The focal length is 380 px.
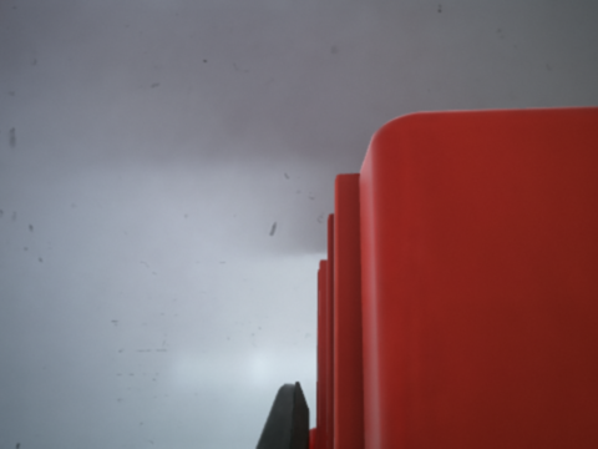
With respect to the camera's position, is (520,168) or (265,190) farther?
(265,190)

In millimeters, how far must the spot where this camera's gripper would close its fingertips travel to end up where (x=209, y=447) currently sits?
184

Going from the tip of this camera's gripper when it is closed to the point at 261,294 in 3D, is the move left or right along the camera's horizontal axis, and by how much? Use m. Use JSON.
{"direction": "left", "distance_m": 0.028}

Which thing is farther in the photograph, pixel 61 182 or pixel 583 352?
pixel 61 182

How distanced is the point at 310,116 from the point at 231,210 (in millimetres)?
70

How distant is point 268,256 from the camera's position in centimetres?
22.6

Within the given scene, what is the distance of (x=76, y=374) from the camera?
240 mm

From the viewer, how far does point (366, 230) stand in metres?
0.04

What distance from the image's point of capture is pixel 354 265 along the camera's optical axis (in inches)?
1.96

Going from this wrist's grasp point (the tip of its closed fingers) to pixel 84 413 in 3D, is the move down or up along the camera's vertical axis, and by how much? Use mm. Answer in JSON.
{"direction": "down", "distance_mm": 73}

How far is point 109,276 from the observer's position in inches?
9.08

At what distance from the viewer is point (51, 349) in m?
0.24

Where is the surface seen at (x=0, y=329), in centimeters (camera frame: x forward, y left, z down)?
(23.7, 18.2, 6.4)

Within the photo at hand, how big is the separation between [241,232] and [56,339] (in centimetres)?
13.3

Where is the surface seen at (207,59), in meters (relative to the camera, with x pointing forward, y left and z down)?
(0.212, 0.051, -0.092)

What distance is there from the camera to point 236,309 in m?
0.23

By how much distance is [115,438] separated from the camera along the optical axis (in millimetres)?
244

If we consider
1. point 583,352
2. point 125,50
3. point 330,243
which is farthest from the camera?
point 125,50

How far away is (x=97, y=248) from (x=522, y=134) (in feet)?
0.78

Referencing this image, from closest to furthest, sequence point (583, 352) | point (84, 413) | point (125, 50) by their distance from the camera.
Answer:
point (583, 352) → point (125, 50) → point (84, 413)

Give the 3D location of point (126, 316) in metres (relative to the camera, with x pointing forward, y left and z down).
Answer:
(0.234, 0.104, 0.055)

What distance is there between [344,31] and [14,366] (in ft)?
0.92

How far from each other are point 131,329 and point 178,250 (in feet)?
0.19

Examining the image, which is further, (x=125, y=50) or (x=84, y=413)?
(x=84, y=413)

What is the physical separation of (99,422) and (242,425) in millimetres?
90

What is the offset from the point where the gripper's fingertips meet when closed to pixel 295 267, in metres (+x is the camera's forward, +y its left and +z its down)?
(0.127, 0.007, -0.020)

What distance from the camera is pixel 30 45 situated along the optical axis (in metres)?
0.21
